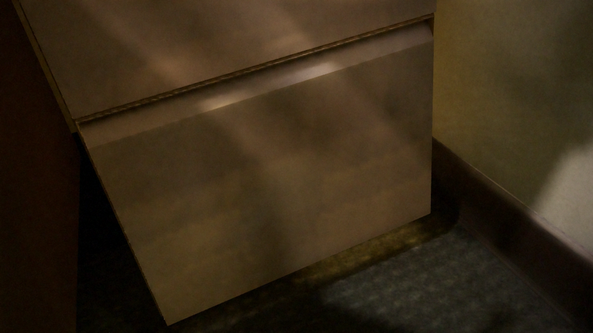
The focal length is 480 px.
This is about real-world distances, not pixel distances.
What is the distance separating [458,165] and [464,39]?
0.20 metres

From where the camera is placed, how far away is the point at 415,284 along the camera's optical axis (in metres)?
0.69

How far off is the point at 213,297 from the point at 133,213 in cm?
16.5

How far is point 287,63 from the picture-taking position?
0.50 metres

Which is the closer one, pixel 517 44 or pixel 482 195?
pixel 517 44

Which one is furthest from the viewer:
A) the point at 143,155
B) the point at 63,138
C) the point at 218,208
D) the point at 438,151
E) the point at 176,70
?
the point at 63,138

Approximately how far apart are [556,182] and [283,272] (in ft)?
1.14

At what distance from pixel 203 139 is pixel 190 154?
2.0cm

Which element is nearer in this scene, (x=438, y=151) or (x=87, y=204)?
(x=438, y=151)

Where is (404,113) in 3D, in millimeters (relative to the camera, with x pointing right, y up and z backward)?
(130, 64, -580)

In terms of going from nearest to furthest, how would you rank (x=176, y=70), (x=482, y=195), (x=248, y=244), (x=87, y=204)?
1. (x=176, y=70)
2. (x=248, y=244)
3. (x=482, y=195)
4. (x=87, y=204)

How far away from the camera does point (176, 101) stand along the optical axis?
0.47 metres

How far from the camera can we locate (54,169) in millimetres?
741

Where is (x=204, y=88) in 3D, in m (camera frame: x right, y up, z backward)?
(-0.091, 0.078, -0.475)

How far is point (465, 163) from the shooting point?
723 mm

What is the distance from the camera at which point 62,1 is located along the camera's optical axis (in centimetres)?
37.9

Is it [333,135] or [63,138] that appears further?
[63,138]

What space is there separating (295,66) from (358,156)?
14.5 centimetres

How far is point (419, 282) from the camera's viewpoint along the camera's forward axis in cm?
69.3

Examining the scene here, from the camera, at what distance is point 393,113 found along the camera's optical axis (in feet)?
1.88

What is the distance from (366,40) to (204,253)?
0.991 feet

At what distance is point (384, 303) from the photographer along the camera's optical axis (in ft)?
2.21

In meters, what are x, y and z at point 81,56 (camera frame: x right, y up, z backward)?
(-0.180, 0.093, -0.404)
